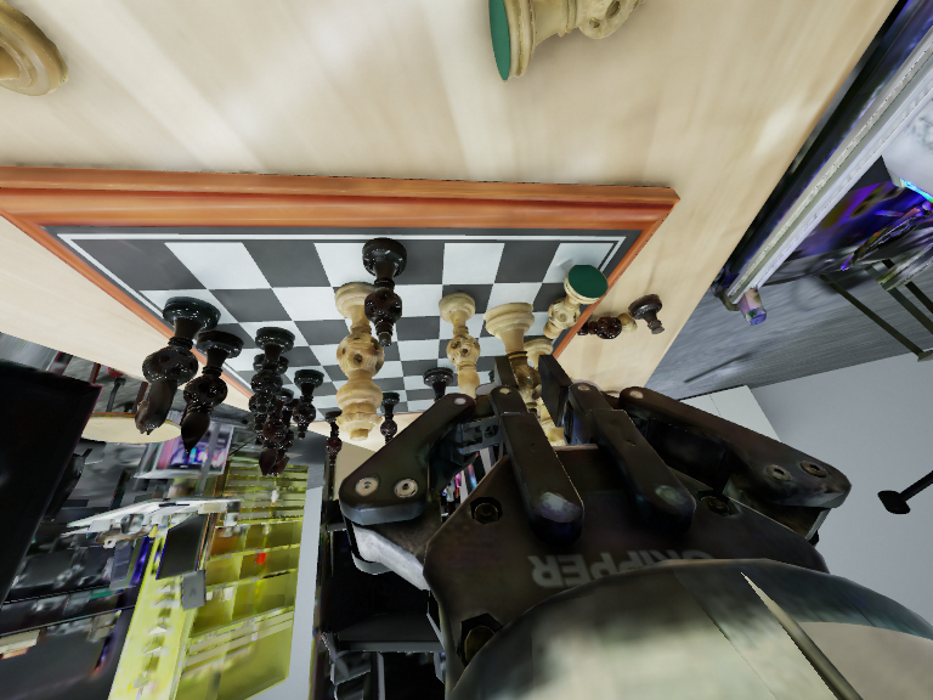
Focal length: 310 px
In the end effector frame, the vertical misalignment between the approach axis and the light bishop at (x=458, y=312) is 0.8 cm up.
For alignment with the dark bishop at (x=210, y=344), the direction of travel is left.
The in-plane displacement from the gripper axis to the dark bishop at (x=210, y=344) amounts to 22.9 cm left and 1.5 cm down.
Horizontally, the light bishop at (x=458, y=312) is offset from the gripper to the left.
